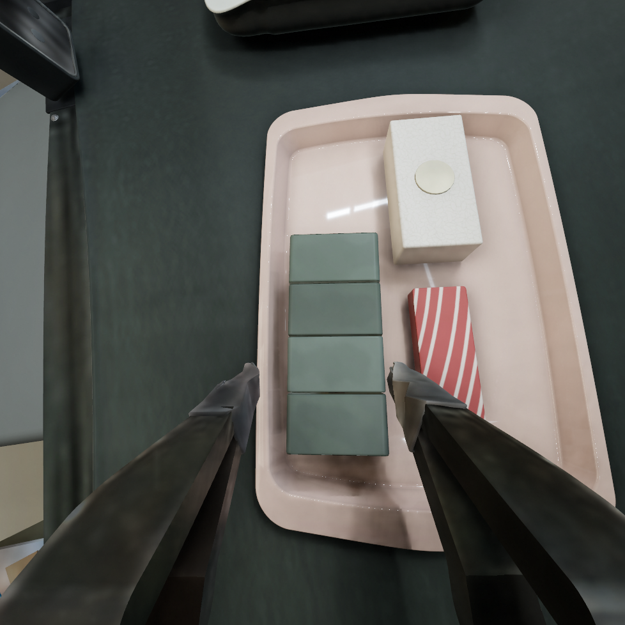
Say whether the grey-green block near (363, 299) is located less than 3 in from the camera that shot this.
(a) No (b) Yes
a

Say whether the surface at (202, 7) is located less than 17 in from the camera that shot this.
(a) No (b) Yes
b

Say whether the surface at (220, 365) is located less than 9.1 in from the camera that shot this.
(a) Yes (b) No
a

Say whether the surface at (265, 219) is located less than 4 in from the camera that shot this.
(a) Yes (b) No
b

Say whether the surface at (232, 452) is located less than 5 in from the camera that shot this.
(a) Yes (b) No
a

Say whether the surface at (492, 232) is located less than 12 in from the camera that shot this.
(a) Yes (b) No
a

